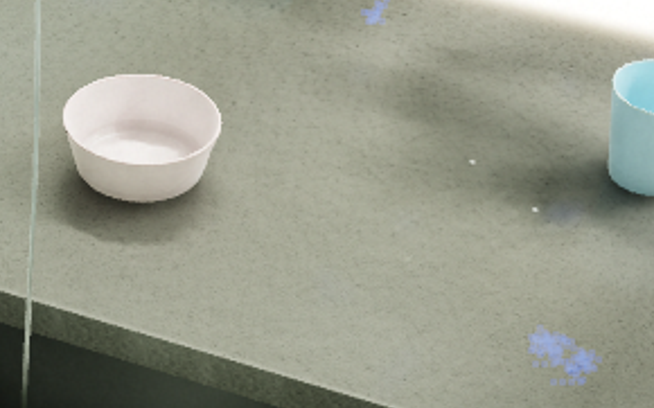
- more distant of pixel (571, 95) / pixel (303, 355): pixel (571, 95)
- farther of pixel (420, 355) and pixel (400, 75): pixel (400, 75)
- which farther pixel (292, 5) vs pixel (393, 307): pixel (292, 5)
- depth to the pink bowl at (111, 152): 1.81 m
